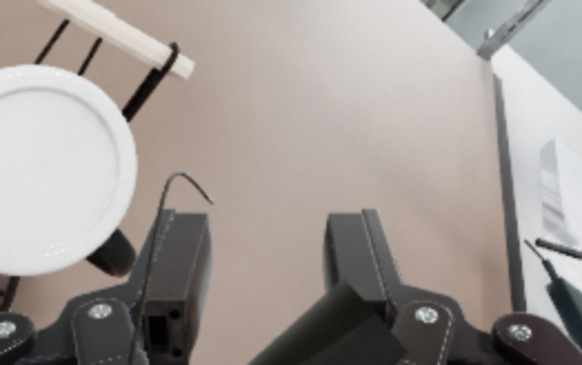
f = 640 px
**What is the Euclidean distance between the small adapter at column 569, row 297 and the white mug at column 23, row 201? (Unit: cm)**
~86.3 cm

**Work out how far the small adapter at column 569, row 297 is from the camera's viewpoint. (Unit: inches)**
~37.0 in

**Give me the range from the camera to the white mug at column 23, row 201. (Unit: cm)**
~26.2 cm

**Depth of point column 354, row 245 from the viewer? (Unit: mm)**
~174 mm

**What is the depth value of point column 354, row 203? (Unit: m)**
~0.739 m

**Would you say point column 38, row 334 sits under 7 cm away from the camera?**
no

